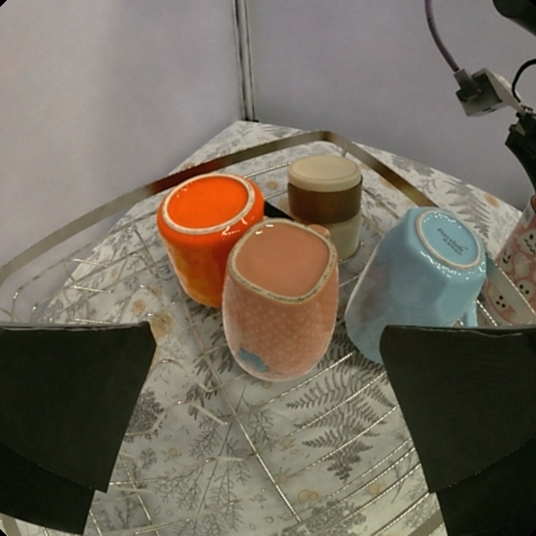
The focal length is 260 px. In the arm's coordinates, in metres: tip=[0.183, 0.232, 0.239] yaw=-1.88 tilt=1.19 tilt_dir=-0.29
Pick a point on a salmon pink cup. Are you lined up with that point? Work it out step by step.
Salmon pink cup: at (300, 299)
Going straight down, the gripper lands at: (272, 388)
Error right in the image ~ 0.015 m
Error up in the image ~ 0.018 m
Image right, in the arm's axes = (cos(yaw), sin(yaw)) = (cos(-1.88), sin(-1.88)) = (-0.304, -0.953)
Image up, in the arm's axes = (-sin(yaw), cos(yaw)) = (0.953, -0.304)
Move = error right * image right + error up * image up = 0.015 * (-0.304, -0.953) + 0.018 * (0.953, -0.304) = (0.013, -0.020) m
New position = tip + move = (0.183, 0.232) + (0.013, -0.020) = (0.196, 0.212) m
Distance to move = sqrt(0.013**2 + (-0.020)**2) = 0.024 m
Lined up (within 0.02 m)? 0.024 >= 0.02, so no
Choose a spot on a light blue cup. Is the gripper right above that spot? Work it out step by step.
Light blue cup: at (445, 252)
Going straight down, the gripper lands at: (272, 388)
Error right in the image ~ 0.099 m
Error up in the image ~ 0.040 m
Image right, in the arm's axes = (cos(yaw), sin(yaw)) = (cos(-1.88), sin(-1.88)) = (-0.304, -0.953)
Image up, in the arm's axes = (-sin(yaw), cos(yaw)) = (0.953, -0.304)
Move = error right * image right + error up * image up = 0.099 * (-0.304, -0.953) + 0.040 * (0.953, -0.304) = (0.008, -0.107) m
New position = tip + move = (0.183, 0.232) + (0.008, -0.107) = (0.191, 0.125) m
Distance to move = sqrt(0.008**2 + (-0.107)**2) = 0.107 m
Lined up (within 0.02 m)? 0.107 >= 0.02, so no
